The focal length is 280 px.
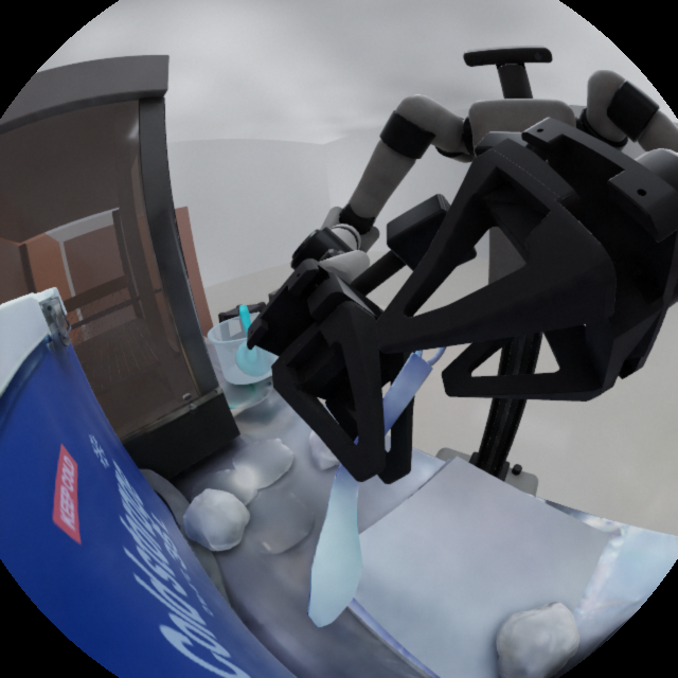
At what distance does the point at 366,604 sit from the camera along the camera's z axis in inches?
7.66

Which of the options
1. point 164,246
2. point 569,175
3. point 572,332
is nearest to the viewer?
point 569,175

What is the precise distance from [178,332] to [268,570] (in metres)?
0.34

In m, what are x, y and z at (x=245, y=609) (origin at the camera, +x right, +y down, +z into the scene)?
(-0.104, 0.301, 0.192)

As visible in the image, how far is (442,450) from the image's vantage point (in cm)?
106.2

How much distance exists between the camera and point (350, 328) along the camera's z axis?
0.13 meters

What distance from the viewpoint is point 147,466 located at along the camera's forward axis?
319mm

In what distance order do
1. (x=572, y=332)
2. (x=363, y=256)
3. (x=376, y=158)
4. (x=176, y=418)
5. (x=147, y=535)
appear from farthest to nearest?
(x=376, y=158) > (x=176, y=418) > (x=363, y=256) > (x=147, y=535) > (x=572, y=332)

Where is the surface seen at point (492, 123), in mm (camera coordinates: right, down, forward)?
(256, -361, 317)

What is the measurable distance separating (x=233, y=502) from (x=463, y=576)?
0.30 meters

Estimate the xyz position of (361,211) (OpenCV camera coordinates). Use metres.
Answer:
(0.044, -0.249, 0.503)

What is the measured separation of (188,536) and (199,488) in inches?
3.87

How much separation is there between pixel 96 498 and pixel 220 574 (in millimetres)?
241

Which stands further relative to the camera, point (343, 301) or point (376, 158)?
point (376, 158)

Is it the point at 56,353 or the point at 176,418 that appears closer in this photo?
the point at 56,353

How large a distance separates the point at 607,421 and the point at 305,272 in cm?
201.4

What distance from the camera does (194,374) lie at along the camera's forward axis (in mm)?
379

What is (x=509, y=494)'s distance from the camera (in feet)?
0.94

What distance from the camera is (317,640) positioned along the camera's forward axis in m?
0.16

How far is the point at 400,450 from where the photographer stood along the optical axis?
12.2 cm

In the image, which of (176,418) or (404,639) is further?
(176,418)

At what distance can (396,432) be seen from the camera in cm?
12.9

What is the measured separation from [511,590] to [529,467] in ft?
3.94
